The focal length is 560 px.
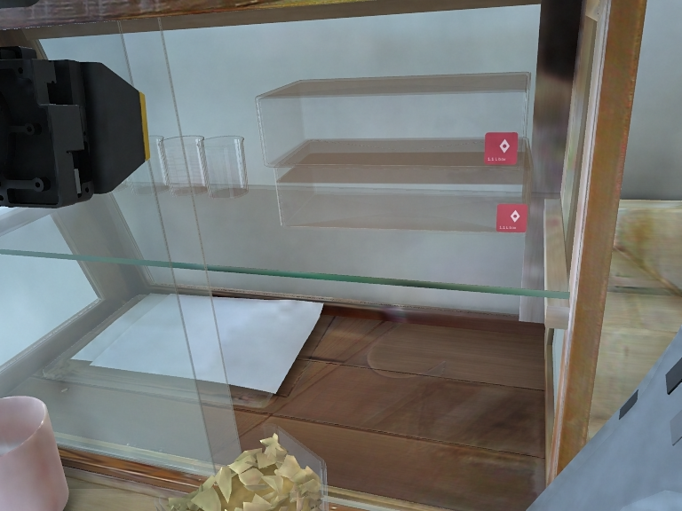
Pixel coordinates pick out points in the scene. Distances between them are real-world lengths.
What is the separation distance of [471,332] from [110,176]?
473 millimetres

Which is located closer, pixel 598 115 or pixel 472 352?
pixel 598 115

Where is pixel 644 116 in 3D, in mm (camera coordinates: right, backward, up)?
(286, -526, 131)

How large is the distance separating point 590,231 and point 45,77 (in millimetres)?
256

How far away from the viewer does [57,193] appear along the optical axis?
23.6 cm

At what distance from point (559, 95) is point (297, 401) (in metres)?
0.36

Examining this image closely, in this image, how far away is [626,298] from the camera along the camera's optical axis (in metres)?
0.49

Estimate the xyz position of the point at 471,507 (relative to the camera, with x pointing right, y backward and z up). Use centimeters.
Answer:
(9.8, -42.2, -19.0)

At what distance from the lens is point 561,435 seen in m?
0.33

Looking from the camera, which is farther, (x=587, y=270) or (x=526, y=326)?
(x=526, y=326)

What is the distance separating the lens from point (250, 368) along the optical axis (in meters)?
0.58

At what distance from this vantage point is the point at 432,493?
17.15 inches

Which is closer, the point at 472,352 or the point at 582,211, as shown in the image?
the point at 582,211

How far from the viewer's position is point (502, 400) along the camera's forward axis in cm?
53.0

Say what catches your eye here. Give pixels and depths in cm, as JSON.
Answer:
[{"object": "glass sliding door", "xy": [181, 253], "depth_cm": 37.9}, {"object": "stacked clear boxes", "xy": [342, 210], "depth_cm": 44.1}, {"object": "clear plastic box", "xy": [360, 112], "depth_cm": 39.5}]

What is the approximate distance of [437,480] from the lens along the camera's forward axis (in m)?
0.45

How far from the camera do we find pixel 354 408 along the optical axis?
534 mm

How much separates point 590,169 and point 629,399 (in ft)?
0.67
